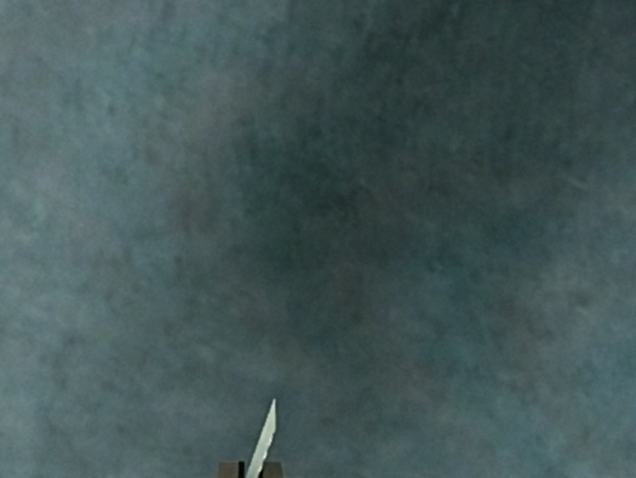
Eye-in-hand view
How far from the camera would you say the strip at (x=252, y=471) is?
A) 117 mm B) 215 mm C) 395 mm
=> B
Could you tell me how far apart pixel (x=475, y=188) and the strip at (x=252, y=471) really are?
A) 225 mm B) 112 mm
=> B
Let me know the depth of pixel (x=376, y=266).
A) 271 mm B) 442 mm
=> A
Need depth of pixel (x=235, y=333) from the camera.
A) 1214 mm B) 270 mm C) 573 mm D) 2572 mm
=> B
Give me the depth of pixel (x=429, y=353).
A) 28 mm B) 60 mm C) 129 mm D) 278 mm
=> D
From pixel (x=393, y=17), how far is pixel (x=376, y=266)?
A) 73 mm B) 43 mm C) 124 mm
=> A
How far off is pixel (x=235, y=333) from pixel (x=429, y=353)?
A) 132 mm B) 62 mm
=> B
